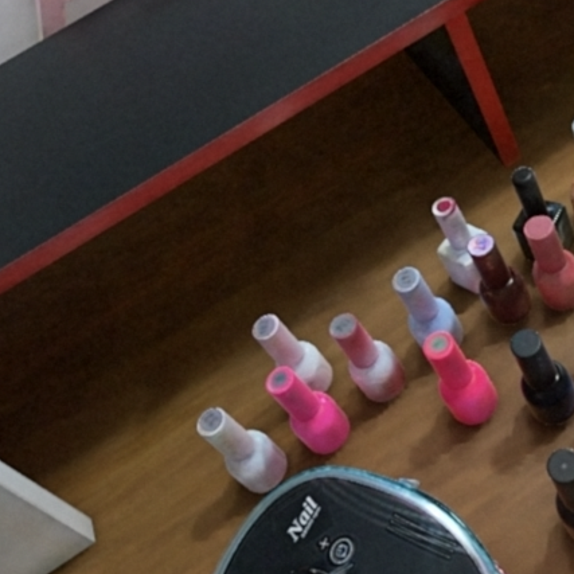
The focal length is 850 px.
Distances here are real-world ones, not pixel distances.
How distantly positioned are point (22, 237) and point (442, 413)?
294 millimetres

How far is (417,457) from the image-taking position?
559mm

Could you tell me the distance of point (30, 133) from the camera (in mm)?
663

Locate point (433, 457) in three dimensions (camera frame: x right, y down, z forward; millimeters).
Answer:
(94, 107, 553)

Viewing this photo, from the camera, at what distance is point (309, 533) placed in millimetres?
459

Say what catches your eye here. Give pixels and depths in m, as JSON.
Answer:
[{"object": "neon pink nail polish bottle", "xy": [460, 397], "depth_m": 0.529}, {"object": "jet black nail polish bottle", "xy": [539, 377], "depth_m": 0.490}]

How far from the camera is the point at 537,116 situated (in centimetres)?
67.6

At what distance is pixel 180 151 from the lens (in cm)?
56.7

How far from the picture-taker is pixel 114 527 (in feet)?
2.108

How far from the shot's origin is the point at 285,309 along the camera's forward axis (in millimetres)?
684

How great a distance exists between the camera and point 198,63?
621 millimetres

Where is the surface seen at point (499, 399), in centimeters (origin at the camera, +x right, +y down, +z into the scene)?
(13.8, 7.3, 55.2)
